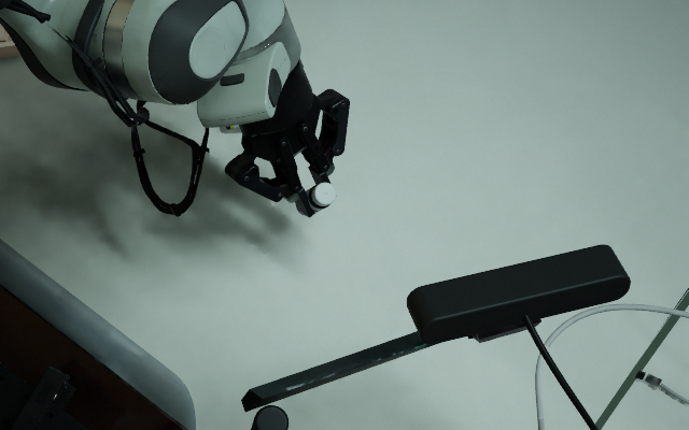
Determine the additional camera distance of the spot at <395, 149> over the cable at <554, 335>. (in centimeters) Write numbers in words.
Twenty centimetres.
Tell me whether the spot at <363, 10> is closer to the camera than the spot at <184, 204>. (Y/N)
N.
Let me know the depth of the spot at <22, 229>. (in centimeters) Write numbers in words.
One hundred forty centimetres.
